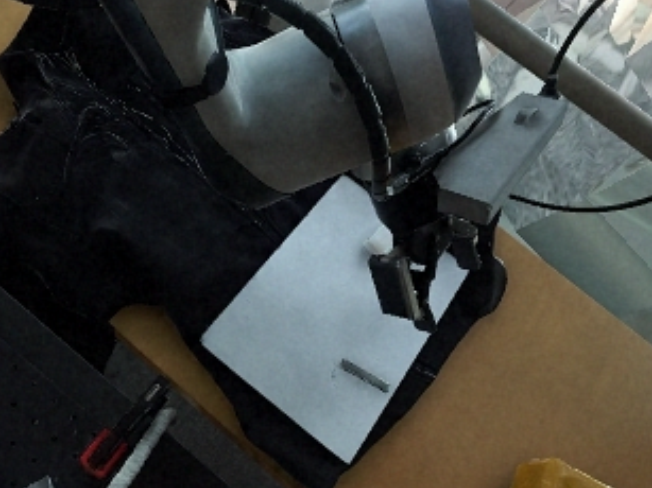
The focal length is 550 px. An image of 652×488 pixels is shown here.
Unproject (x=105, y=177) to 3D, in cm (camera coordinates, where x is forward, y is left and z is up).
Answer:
(57.9, 24.6, 7.4)

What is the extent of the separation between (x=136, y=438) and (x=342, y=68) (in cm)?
40.4

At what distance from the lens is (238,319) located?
1.901ft

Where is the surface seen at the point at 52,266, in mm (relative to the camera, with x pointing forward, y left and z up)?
(539, 291, -23)

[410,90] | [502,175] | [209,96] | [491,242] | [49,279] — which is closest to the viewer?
[209,96]

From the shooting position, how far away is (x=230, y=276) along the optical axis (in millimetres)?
596

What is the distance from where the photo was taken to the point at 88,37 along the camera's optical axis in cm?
64.2

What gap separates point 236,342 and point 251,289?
6.5cm

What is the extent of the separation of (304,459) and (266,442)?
0.042 metres

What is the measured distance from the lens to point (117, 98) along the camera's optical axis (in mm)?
657

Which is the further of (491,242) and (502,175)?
(491,242)

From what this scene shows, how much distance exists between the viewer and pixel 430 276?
50.5 cm

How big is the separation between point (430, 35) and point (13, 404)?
1.541ft

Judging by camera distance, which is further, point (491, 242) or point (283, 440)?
point (491, 242)

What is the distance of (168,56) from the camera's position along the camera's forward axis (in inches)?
9.17

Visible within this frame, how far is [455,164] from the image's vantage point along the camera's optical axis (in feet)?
1.398

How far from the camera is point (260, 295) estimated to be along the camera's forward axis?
0.601 meters
